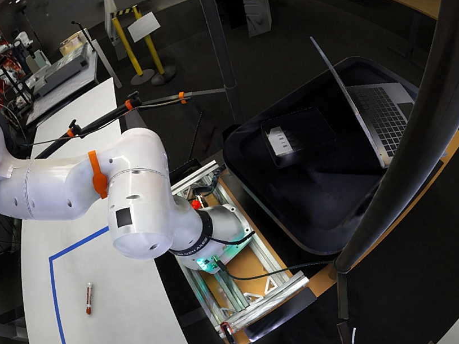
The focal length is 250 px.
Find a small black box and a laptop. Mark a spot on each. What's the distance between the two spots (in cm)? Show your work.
Small black box: at (290, 141), depth ≈ 55.4 cm
Laptop: at (384, 120), depth ≈ 57.6 cm
Gap across the image ≈ 28.2 cm
Depth gap = 57.6 − 55.4 = 2.2 cm
Total distance = √(gap across the image² + depth gap²) = √(28.2² + 2.2²) = 28.3 cm
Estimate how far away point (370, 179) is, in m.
0.528
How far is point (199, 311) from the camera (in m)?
1.272
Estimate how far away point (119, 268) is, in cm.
75.5
